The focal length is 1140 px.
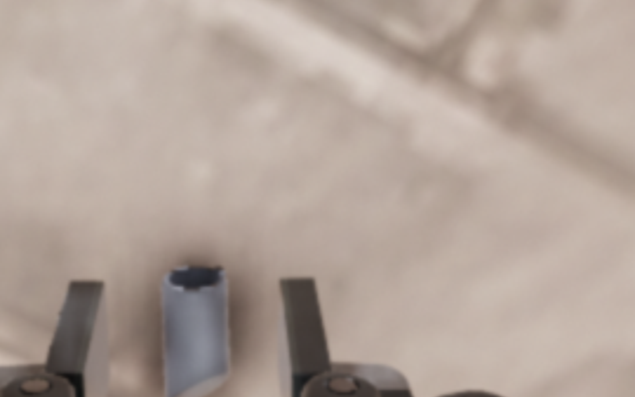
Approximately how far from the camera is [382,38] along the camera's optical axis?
0.243 meters

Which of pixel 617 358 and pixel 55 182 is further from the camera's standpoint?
pixel 617 358

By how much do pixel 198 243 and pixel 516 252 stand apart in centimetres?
7.2

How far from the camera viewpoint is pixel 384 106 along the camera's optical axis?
0.248 m

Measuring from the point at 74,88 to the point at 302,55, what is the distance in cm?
4.9

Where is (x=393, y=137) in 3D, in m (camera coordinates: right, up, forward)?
(0.016, 0.013, 0.250)

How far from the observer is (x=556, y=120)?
0.252 m

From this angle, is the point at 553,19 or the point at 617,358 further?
the point at 617,358

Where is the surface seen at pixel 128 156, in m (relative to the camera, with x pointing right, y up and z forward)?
(-0.041, 0.009, 0.246)

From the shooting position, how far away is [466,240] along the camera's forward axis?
26.0 cm

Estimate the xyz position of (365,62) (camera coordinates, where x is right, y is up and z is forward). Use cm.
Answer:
(1.0, 2.9, 24.4)

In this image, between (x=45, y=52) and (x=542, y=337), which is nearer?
(x=45, y=52)

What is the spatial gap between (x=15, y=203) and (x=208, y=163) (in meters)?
0.044

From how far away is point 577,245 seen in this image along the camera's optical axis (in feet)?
0.862

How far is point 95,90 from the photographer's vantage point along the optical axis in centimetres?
24.1

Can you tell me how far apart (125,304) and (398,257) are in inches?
2.49

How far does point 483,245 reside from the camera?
0.261 metres

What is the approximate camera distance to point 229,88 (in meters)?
0.243

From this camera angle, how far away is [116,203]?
25.0 centimetres

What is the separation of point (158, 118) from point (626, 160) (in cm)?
10.3

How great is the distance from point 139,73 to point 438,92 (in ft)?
0.210
